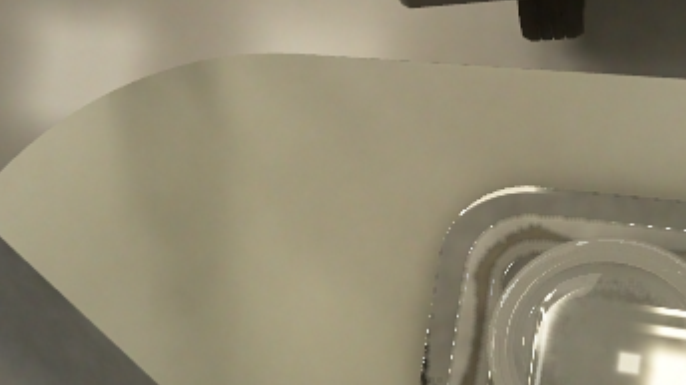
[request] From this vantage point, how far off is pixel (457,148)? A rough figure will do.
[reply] In this image, the depth of pixel (457,148) is roughly 40cm.
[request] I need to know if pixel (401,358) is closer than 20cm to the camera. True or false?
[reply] false
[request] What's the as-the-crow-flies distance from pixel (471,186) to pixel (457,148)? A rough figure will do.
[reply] Pixel (471,186) and pixel (457,148) sit about 2cm from each other.
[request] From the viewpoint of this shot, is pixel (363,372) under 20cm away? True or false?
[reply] false
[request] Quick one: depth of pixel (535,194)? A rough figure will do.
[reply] Measured from the camera, pixel (535,194) is 37cm away.
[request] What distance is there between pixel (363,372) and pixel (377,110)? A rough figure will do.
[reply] The vector from pixel (363,372) to pixel (377,110) has a length of 12cm.
